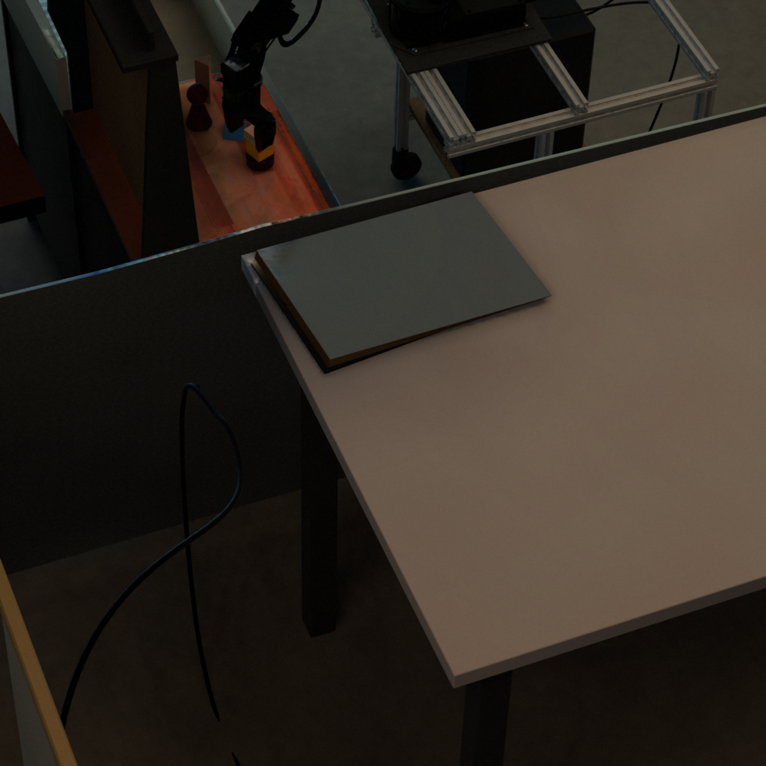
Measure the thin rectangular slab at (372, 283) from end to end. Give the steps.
Real size ≈ 31.1 cm
Endpoints: (284, 314), (507, 237)
Size in pixels = √((507 - 284)² + (314 - 237)²) = 236 px
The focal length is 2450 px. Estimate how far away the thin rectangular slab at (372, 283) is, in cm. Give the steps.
Depth = focal length · real size / size in pixels = 2450 · 31.1 / 236 = 322.9 cm
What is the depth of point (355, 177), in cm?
426.1
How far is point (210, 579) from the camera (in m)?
3.67
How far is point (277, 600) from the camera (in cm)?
364.9
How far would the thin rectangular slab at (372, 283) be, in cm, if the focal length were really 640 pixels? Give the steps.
Depth = focal length · real size / size in pixels = 640 · 31.1 / 236 = 84.3 cm
